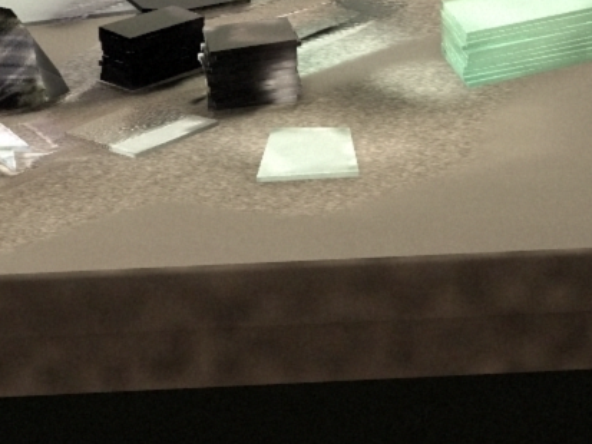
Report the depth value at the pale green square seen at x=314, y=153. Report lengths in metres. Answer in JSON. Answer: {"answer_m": 2.39}
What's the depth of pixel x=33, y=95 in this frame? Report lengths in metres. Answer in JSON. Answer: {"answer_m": 2.49}
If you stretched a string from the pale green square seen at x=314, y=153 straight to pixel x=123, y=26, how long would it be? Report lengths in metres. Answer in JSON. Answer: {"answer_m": 0.22}
